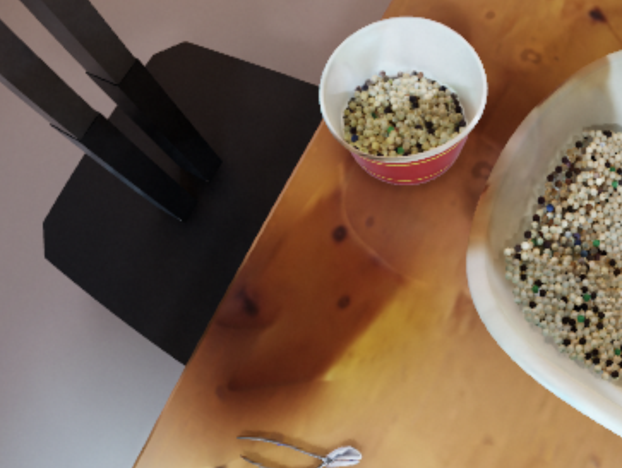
Relative to the round tapered container at (x=360, y=102), how far back does the spot at (x=11, y=172) sit?
103.6 cm
Relative to the spot at (x=578, y=444), how far back does the spot at (x=293, y=225) sit?
9.1 cm
Relative to the small metal tweezers at (x=345, y=458), how far back does the spot at (x=406, y=199) sit?
5.1 cm
Relative to the spot at (x=167, y=294), how far back does the spot at (x=185, y=9) sit?
56.3 cm
Depth to the spot at (x=525, y=467), please.
29.5 cm
Could you work out the distance between the round tapered container at (x=360, y=102) and the small metal tweezers at (x=345, y=458)?
27.0 cm
